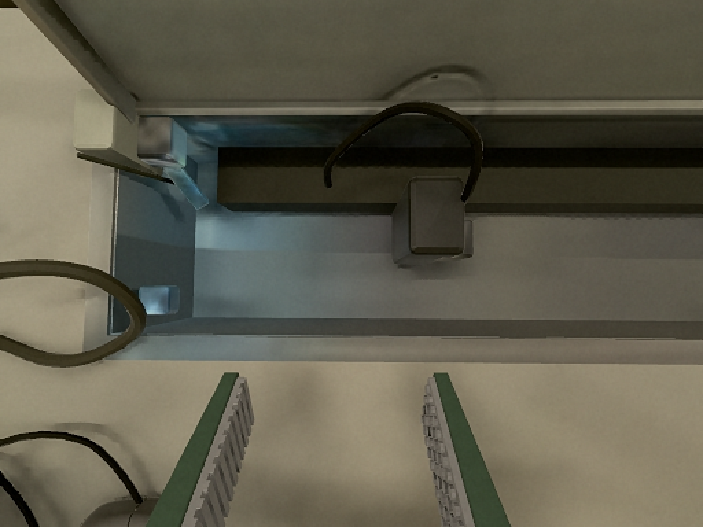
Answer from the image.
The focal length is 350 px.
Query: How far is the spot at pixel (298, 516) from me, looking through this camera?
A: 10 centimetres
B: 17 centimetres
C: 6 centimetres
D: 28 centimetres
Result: B: 17 centimetres
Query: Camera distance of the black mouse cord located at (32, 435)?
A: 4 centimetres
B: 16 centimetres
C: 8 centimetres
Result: B: 16 centimetres
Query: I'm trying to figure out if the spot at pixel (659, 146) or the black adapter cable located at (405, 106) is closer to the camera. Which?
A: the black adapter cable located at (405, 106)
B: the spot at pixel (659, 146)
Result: A: the black adapter cable located at (405, 106)
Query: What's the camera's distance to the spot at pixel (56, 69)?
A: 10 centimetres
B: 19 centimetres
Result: B: 19 centimetres
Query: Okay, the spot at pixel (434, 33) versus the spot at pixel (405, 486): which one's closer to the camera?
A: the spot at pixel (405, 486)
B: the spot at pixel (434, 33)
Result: B: the spot at pixel (434, 33)
